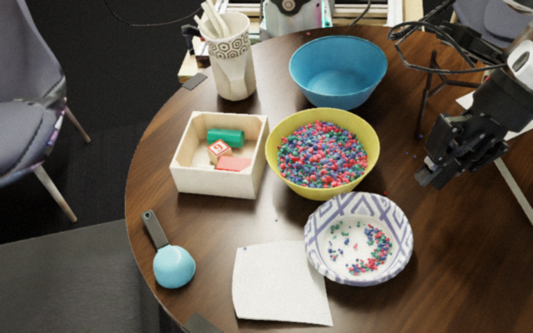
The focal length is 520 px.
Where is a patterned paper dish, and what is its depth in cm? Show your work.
Pixel: (352, 205)
Edges: (303, 238), (412, 238)
Size in pixels = 412 - 303 = 109 px
Actual size ~ 14.9 cm
Distance from the camera = focal length * actual size / size in pixels = 520 * 14.9 / 109 = 71.1 cm
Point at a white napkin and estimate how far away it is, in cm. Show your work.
Pixel: (268, 276)
Edges: (232, 283), (324, 283)
Size in pixels = 324 - 232 = 92 px
Actual size ~ 12.8 cm
Distance from the camera = focal length * actual size / size in pixels = 520 * 12.8 / 92 = 72.3 cm
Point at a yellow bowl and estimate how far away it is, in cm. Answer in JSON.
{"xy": [350, 122], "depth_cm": 84.7}
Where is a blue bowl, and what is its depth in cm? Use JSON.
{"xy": [336, 81], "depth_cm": 99.9}
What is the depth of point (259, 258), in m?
0.752
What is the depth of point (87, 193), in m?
2.289
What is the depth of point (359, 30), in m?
1.107
